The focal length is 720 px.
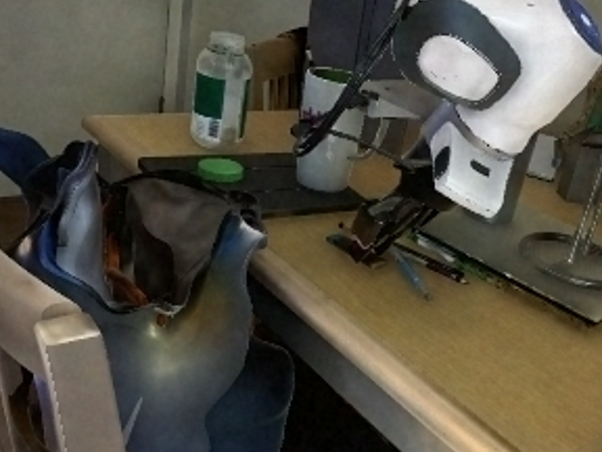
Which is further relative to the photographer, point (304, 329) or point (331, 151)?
point (331, 151)

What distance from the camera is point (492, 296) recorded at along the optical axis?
786 mm

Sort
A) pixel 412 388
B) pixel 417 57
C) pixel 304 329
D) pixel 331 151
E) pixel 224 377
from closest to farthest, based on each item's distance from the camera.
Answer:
1. pixel 417 57
2. pixel 412 388
3. pixel 224 377
4. pixel 304 329
5. pixel 331 151

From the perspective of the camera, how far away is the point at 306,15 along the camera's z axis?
214.0cm

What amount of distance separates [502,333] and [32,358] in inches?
17.16

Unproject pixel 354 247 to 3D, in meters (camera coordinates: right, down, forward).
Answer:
(0.060, 0.024, 0.797)

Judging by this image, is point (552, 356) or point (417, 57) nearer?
point (417, 57)

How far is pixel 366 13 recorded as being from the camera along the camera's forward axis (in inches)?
44.10

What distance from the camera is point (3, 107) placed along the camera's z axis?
247.1cm

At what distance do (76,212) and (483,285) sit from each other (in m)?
0.445

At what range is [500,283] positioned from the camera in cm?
80.2

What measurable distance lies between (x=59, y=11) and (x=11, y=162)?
1902 millimetres

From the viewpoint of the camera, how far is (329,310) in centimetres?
71.7

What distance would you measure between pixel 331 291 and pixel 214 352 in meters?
0.155

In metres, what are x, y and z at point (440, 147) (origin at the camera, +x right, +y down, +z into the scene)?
(0.129, -0.073, 0.650)

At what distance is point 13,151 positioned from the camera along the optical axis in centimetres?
72.5

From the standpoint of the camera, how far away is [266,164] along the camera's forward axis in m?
1.032
